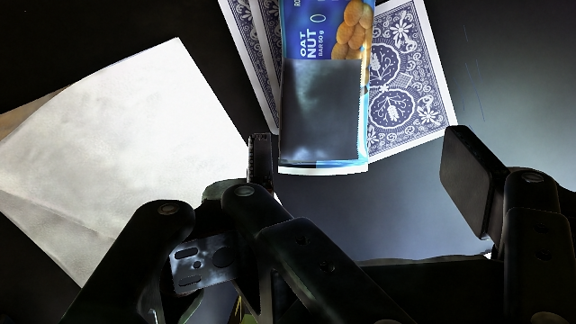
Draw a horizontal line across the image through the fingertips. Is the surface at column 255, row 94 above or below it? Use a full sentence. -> In the image, the surface at column 255, row 94 is above the fingertips.
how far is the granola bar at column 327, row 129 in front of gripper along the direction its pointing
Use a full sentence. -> Ignoring sideways offset, the granola bar at column 327, row 129 is ahead of the fingertips along the gripper's pointing direction by 8.7 centimeters.
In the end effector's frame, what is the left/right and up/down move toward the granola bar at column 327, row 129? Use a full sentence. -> To center the granola bar at column 327, row 129 on the tool axis, the gripper moves 0.2 centimeters to the right and 3.0 centimeters down.
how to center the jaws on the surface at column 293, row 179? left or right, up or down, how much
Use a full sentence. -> For the TCP to aim directly at the surface at column 293, row 179, the required in-plane correction is 1.3 centimeters to the left and 7.8 centimeters down.
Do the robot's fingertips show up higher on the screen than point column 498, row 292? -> Yes.
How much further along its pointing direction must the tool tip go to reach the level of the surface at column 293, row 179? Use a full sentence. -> The axial distance from the jaws to the surface at column 293, row 179 is 12.0 centimeters.
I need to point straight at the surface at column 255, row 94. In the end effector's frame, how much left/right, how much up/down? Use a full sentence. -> In the gripper's own frame, pointing the fingers straight at the surface at column 255, row 94 calls for a shift of 3.6 centimeters to the left and 1.8 centimeters down.
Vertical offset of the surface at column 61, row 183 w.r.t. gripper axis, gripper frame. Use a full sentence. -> In the eye-in-hand camera, the up/down gap between the gripper's aim and the surface at column 61, row 183 is 6.5 centimeters down.
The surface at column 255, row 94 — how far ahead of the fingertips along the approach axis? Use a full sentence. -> The remaining forward travel before the fingers are even with the surface at column 255, row 94 is 11.0 centimeters.
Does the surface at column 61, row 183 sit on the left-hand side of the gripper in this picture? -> yes
